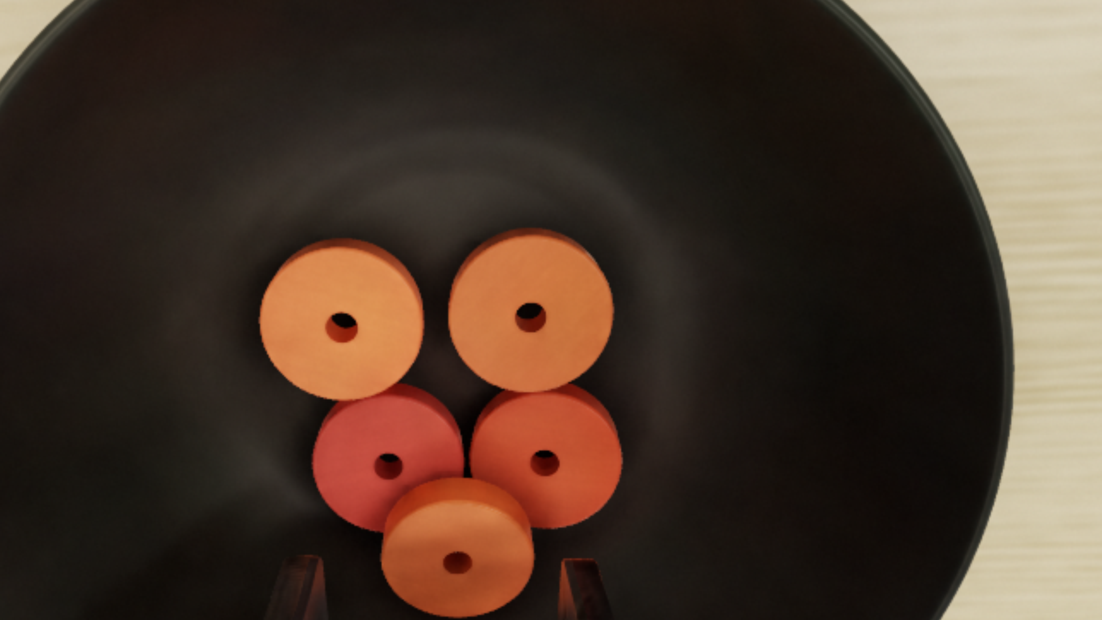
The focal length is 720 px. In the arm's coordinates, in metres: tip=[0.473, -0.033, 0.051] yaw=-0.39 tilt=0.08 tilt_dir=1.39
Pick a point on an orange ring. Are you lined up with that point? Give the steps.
Orange ring: pixel (449, 531)
Spot straight below the gripper: (443, 541)
Offset right in the image ≈ 0.001 m
Offset up in the image ≈ 0.003 m
Image right, in the arm's axes = (cos(yaw), sin(yaw)) = (cos(-0.39), sin(-0.39)) = (0.925, -0.380)
Image up, in the arm's axes = (-sin(yaw), cos(yaw)) = (0.380, 0.925)
Move = offset right × image right + offset up × image up = 0.001 × (0.925, -0.380) + 0.003 × (0.380, 0.925) = (0.002, 0.002) m
Target = tip + move = (0.473, -0.033) + (0.002, 0.002) = (0.475, -0.031) m
Length of the move = √(0.002² + 0.002²) = 0.003 m
Lined up (within 0.02 m)? 0.003 < 0.02, so yes
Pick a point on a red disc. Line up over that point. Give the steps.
Red disc: pixel (591, 442)
Spot straight below the gripper: (443, 541)
Offset right in the image ≈ 0.035 m
Offset up in the image ≈ 0.021 m
Image right, in the arm's axes = (cos(yaw), sin(yaw)) = (cos(-0.39), sin(-0.39)) = (0.925, -0.380)
Image up, in the arm's axes = (-sin(yaw), cos(yaw)) = (0.380, 0.925)
Move = offset right × image right + offset up × image up = 0.035 × (0.925, -0.380) + 0.021 × (0.380, 0.925) = (0.040, 0.006) m
Target = tip + move = (0.473, -0.033) + (0.040, 0.006) = (0.513, -0.027) m
Length of the move = √(0.040² + 0.006²) = 0.040 m
Lined up before the move (within 0.02 m)? 0.040 ≥ 0.02, so no
